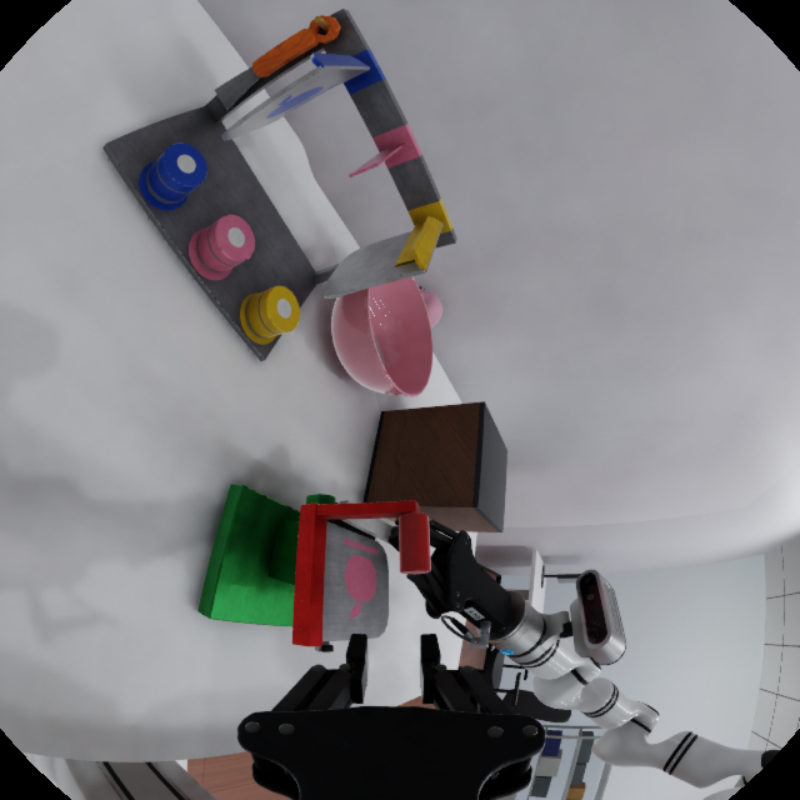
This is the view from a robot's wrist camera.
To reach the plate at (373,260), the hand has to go left.
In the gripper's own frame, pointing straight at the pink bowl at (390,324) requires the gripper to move up.
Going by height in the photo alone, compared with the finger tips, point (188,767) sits lower.
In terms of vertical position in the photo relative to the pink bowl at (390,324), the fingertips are further down.
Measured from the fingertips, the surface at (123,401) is 20.3 cm away.
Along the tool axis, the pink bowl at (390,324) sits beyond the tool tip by 29.0 cm.
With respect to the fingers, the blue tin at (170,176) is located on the left.
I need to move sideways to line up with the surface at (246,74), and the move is 11.5 cm left.
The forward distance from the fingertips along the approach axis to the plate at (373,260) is 10.6 cm.
